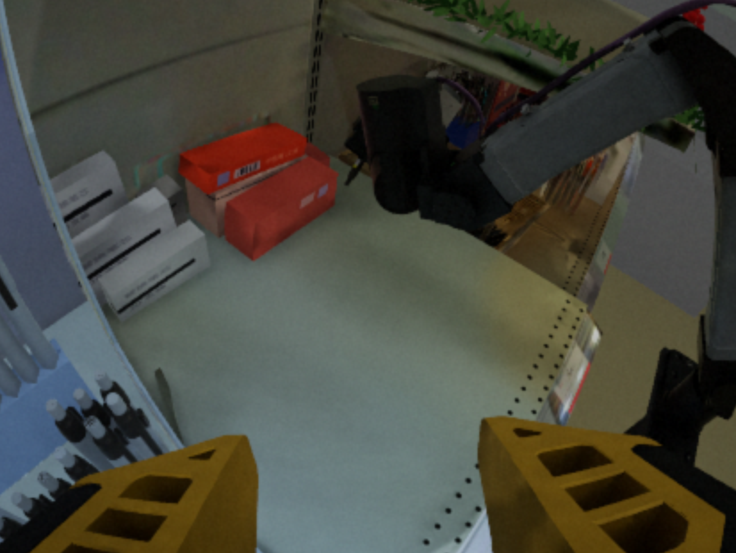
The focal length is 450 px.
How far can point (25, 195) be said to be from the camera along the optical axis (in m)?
0.20

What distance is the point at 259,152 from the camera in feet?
1.73

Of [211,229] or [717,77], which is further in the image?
[211,229]

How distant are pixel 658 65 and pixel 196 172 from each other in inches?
18.38

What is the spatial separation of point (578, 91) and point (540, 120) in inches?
1.49

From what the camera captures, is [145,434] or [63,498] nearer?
[63,498]

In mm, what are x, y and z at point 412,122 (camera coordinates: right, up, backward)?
(39, 133, -369)

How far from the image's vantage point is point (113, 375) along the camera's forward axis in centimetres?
24.0

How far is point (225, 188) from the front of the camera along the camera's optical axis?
0.50 metres

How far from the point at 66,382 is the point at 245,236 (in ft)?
1.08

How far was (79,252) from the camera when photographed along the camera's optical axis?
38.6 cm

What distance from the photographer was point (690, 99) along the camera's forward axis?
233 mm

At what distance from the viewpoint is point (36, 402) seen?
17.4 cm

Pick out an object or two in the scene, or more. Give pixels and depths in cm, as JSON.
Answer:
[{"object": "red box", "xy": [246, 147], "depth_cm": 53.1}]

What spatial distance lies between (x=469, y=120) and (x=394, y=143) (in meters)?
0.60

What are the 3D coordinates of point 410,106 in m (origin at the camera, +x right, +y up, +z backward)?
(0.037, 0.144, -0.360)

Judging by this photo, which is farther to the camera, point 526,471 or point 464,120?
point 464,120

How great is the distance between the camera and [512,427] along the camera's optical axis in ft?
0.27
